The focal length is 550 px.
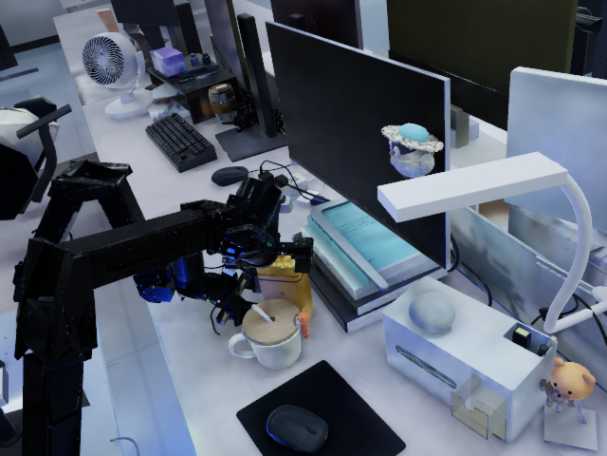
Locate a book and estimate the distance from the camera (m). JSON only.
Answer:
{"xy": [347, 281], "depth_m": 1.016}

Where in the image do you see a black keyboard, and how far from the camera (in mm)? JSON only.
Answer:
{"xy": [186, 138], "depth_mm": 1756}

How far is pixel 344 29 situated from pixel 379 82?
73.2 cm

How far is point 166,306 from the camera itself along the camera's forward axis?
114.9 centimetres

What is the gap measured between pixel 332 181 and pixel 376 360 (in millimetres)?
353

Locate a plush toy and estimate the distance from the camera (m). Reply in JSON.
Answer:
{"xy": [415, 144], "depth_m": 0.686}

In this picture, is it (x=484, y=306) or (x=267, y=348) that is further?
(x=267, y=348)

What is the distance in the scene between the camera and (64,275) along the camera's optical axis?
558 millimetres

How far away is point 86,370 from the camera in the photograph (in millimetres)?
1036

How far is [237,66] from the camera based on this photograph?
4.720 ft

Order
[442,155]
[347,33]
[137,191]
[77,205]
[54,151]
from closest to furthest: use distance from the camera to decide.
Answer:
[442,155] → [77,205] → [347,33] → [137,191] → [54,151]

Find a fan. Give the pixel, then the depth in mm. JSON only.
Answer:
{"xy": [109, 51], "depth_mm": 1995}

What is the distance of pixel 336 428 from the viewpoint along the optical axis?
0.841 metres

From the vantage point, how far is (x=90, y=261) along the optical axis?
0.590m

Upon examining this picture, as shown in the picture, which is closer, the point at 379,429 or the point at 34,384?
the point at 34,384

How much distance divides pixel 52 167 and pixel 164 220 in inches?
82.18

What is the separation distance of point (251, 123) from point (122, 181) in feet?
3.070

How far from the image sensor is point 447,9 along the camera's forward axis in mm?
1130

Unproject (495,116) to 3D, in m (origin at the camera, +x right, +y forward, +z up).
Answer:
(0.383, 1.098, 0.222)

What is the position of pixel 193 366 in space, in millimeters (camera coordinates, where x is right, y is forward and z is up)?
(-199, 998, -250)

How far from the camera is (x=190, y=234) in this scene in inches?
27.54
